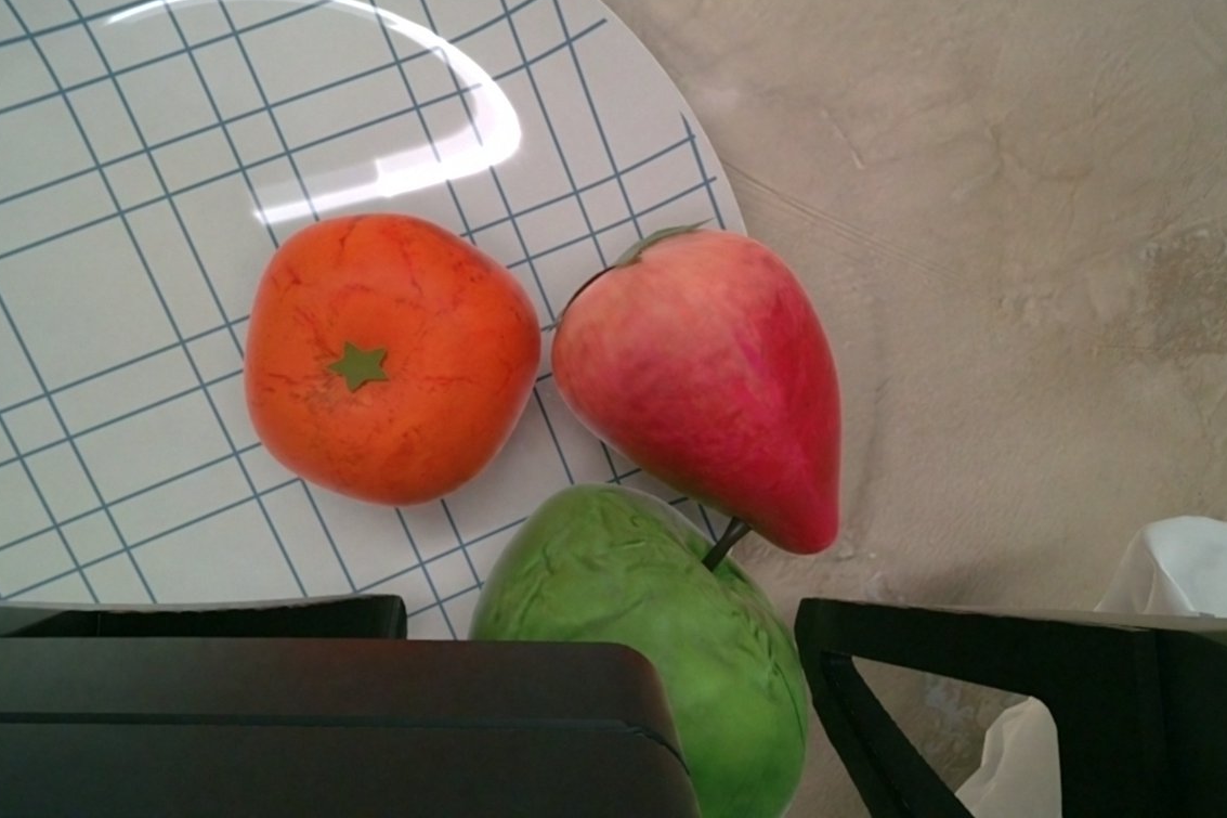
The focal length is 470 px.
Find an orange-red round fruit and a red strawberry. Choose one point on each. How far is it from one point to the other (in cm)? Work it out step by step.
Orange-red round fruit: pixel (373, 326), depth ≈ 8.1 cm
Red strawberry: pixel (761, 414), depth ≈ 7.9 cm
Offset in the image plane ≈ 6.7 cm
Depth offset = 8.1 - 7.9 = 0.2 cm
Distance = √(offset in the image plane² + depth offset²) = √(6.7² + 0.2²) = 6.7 cm
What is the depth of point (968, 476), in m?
0.156
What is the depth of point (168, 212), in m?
0.123
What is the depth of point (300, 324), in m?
0.079
